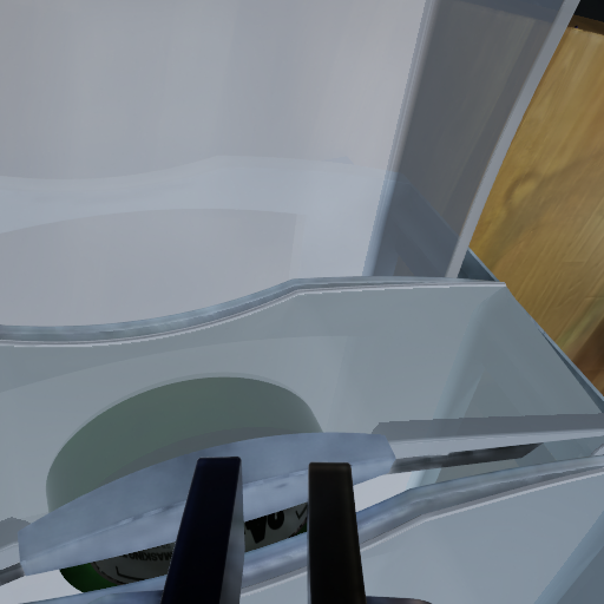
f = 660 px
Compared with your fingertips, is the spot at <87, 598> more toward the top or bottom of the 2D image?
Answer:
Bottom.
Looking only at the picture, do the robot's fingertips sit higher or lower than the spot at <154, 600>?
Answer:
Higher.
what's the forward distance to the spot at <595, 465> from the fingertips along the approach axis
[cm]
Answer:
5.6 cm.
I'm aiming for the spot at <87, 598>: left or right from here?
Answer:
Left.
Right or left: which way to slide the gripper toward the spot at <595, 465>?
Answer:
Right.
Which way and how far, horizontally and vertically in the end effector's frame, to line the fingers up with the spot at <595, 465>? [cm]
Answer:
Right 8.3 cm and down 3.3 cm.
